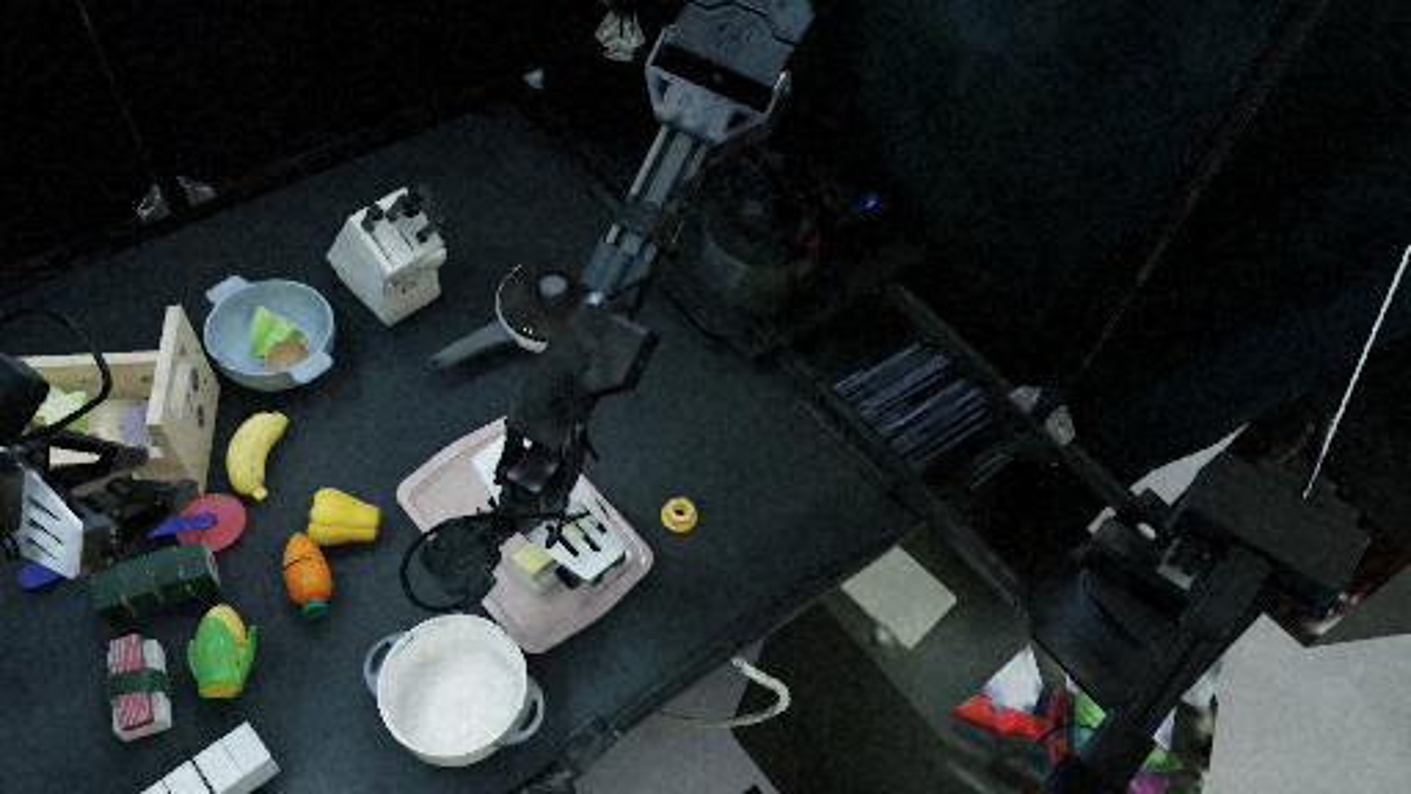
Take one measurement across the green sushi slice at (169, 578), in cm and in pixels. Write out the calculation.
Physical span ≈ 4.6 cm
Edges: (160, 551), (178, 601)
Span in pixels = sqrt((178 - 160)^2 + (601 - 551)^2) = 53 px
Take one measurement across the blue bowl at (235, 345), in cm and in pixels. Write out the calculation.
Physical span ≈ 12.5 cm
Edges: (204, 329), (333, 340)
Span in pixels = sqrt((333 - 204)^2 + (340 - 329)^2) = 129 px
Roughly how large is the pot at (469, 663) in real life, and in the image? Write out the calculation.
Physical span ≈ 11.7 cm
Edges: (383, 721), (523, 656)
Span in pixels = sqrt((523 - 383)^2 + (721 - 656)^2) = 154 px
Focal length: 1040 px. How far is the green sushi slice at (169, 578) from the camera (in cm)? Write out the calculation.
Distance = focal length * physical span / span in pixels = 1040 * 4.6 / 53 = 90.3 cm
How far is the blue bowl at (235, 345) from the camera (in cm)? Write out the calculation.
Distance = focal length * physical span / span in pixels = 1040 * 12.5 / 129 = 100.8 cm
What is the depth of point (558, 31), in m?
1.336
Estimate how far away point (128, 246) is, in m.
1.117
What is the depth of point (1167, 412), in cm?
103.0
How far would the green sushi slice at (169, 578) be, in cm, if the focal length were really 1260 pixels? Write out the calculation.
Distance = focal length * physical span / span in pixels = 1260 * 4.6 / 53 = 109.4 cm
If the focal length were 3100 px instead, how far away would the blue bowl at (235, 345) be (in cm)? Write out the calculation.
Distance = focal length * physical span / span in pixels = 3100 * 12.5 / 129 = 300.4 cm
